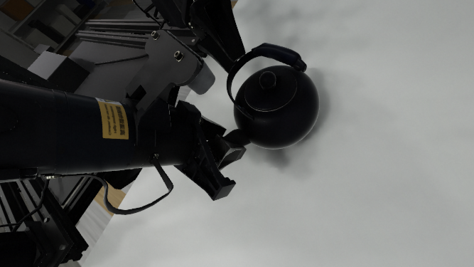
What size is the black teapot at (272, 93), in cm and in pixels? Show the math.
Real span ≈ 14.0 cm
Edge pixels: (265, 148), (279, 46)
Apparent span = √((279 − 265)² + (148 − 46)²) = 103 px
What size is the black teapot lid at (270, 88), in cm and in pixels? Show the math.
Real span ≈ 7.2 cm
Edge pixels: (246, 101), (294, 77)
Apparent span = √((294 − 246)² + (101 − 77)²) = 54 px
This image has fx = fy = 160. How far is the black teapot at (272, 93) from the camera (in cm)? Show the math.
Depth = focal length × real span / apparent span = 160 × 14.0 / 103 = 21.7 cm
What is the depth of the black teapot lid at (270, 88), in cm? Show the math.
Depth = focal length × real span / apparent span = 160 × 7.2 / 54 = 21.3 cm
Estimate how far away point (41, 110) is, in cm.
8.7
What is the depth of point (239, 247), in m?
0.24
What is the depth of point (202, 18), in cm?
19.4
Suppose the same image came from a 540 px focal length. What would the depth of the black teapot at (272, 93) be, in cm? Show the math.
Depth = focal length × real span / apparent span = 540 × 14.0 / 103 = 73.4 cm
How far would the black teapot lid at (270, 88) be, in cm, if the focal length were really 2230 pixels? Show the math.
Depth = focal length × real span / apparent span = 2230 × 7.2 / 54 = 297.3 cm
